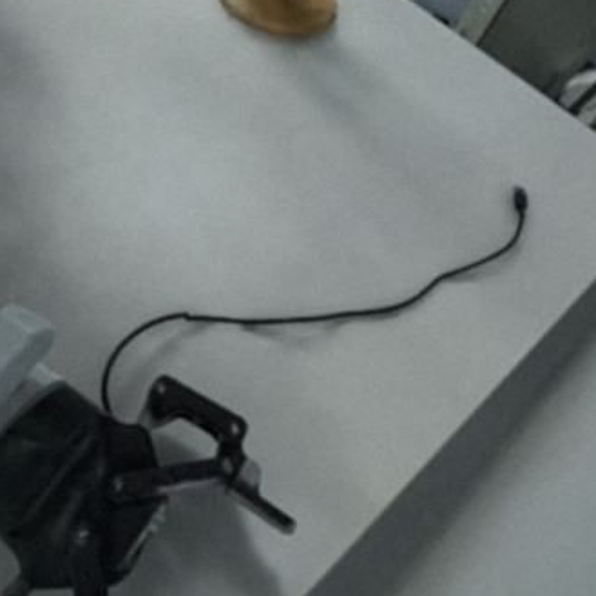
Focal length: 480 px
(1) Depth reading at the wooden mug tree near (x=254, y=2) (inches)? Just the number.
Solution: 21.5
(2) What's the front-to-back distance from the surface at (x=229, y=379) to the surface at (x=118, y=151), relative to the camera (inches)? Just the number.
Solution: 2.3
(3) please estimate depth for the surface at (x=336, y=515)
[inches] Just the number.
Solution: 13.2
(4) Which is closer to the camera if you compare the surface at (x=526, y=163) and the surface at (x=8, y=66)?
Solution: surface at (x=8, y=66)
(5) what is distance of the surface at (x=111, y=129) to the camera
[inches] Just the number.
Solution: 16.4
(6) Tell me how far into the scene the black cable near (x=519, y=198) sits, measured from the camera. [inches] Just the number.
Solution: 19.8
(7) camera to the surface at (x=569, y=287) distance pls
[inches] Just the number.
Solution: 18.9
